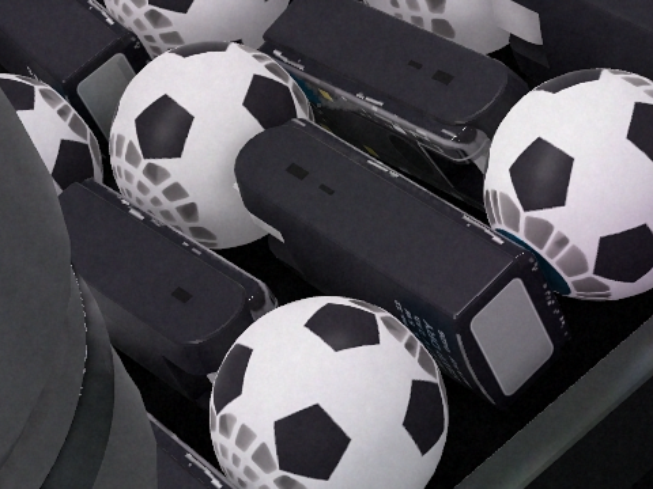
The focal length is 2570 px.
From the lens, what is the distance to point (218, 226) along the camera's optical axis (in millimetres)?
792

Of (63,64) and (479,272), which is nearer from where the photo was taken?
(479,272)

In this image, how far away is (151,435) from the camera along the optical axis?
0.438 m

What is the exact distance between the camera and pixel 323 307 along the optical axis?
69.6cm

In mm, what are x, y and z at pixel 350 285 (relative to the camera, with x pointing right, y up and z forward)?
(7, -12, 743)

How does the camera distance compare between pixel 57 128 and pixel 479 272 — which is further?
pixel 57 128

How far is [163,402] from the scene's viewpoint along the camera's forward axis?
78.9 centimetres

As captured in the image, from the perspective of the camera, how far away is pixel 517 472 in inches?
26.84

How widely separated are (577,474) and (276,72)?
180 millimetres

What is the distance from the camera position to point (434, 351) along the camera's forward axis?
72.3cm

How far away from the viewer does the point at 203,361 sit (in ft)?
2.383

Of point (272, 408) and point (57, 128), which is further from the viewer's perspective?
point (57, 128)

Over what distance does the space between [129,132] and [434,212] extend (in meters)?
0.115

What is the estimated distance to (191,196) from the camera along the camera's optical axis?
2.576 feet

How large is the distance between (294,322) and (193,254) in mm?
73

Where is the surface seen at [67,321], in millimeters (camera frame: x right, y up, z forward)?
(-40, -12, 393)

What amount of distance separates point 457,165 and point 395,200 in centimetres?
4.4
